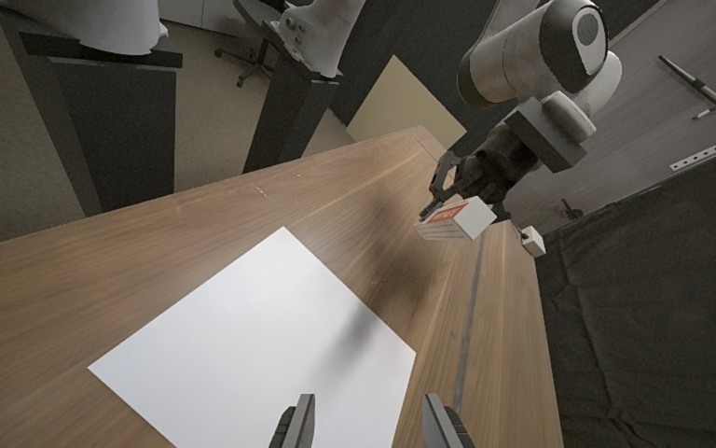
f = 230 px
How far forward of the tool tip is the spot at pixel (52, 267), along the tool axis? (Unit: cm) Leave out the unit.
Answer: 7.2
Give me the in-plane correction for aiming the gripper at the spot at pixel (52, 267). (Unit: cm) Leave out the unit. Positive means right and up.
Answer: (-26.2, 6.3)
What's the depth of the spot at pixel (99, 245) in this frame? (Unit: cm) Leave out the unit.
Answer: 21.3
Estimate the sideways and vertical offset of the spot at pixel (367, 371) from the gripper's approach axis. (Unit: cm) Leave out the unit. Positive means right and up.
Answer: (0.7, -8.8)
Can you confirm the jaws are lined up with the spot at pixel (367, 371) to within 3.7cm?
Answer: Nope.
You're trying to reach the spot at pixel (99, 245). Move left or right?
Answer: left
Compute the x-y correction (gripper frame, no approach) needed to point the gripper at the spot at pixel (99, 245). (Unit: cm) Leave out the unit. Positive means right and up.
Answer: (-25.0, 8.0)
